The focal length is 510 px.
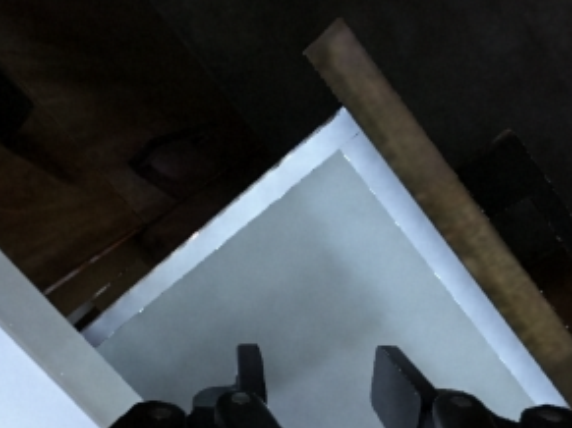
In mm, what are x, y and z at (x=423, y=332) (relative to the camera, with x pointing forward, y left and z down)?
(359, -94, 88)

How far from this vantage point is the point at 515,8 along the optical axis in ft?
3.169

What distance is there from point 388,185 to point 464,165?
0.062 meters

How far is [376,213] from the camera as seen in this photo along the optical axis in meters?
0.345

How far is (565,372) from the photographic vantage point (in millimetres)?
242

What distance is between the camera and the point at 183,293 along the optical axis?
37.7 cm

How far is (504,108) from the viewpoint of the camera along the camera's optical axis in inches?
39.38

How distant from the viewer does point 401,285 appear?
1.160 ft

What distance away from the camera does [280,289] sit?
0.366 m

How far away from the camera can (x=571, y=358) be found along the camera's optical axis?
24.0cm

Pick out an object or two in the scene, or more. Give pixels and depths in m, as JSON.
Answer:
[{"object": "dark brown panel", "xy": [185, 122], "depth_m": 0.674}]

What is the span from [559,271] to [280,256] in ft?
2.218

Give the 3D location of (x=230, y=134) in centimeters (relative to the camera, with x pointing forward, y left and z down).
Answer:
(81.2, 9.2, -11.1)

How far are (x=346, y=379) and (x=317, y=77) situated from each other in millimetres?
749
